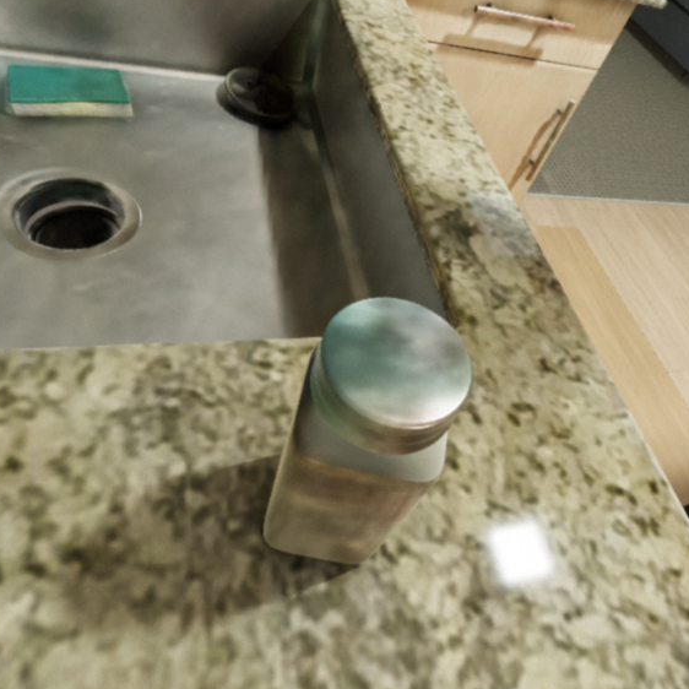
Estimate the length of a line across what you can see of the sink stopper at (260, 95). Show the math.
Physical size ≈ 9.4 cm
Endpoints: (225, 78), (294, 112)
Size in the image = sqrt((294 - 225)^2 + (112 - 78)^2) = 77 px
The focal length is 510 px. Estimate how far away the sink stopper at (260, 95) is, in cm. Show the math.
Distance from the camera = focal length * physical size / size in the image = 510 * 9.4 / 77 = 62.3 cm
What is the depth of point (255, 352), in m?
0.267
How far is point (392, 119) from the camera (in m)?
0.440
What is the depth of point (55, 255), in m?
0.435
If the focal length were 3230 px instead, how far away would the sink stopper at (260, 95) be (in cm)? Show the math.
Distance from the camera = focal length * physical size / size in the image = 3230 * 9.4 / 77 = 394.3 cm
